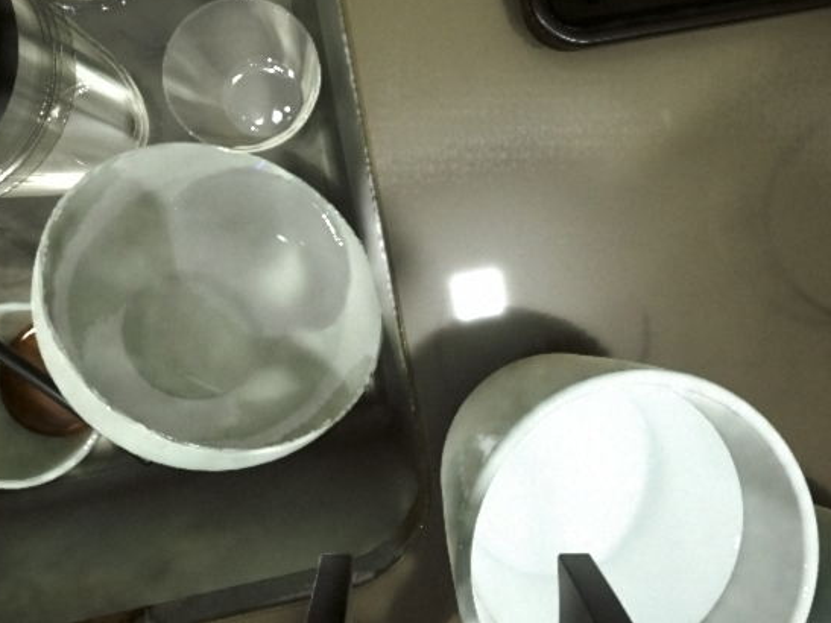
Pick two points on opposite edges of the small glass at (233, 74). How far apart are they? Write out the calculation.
True size ≈ 7.6 cm
Endpoints: (162, 74), (320, 74)
Size in the image = 320 - 162 = 158 px
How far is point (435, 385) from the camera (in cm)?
23.3
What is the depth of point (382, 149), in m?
0.232
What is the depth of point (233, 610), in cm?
22.9
